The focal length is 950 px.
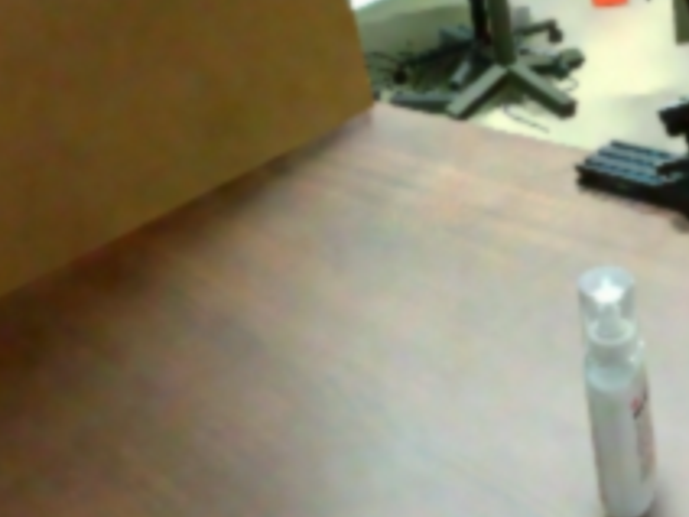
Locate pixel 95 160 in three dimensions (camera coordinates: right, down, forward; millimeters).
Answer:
(-243, -98, 966)

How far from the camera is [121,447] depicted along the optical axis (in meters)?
0.70

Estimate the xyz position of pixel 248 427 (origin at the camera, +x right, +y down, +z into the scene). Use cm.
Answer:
(-6.5, 11.8, 68.7)

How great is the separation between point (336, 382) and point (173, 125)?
41.4 cm

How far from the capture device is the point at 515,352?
0.68 m

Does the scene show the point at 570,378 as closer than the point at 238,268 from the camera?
Yes

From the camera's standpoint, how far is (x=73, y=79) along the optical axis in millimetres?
928

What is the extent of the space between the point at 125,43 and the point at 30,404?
36.7cm

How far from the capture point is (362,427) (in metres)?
0.66

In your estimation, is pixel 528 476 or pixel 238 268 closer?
pixel 528 476

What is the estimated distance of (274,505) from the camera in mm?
614

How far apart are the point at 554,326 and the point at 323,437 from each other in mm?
188

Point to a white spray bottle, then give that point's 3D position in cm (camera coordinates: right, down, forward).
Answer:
(612,440), at (14.3, 9.7, 49.8)

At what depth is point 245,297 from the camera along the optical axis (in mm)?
841

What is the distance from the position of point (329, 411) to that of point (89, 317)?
0.971 feet

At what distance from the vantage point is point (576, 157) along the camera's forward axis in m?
0.92

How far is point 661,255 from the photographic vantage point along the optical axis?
0.74 m
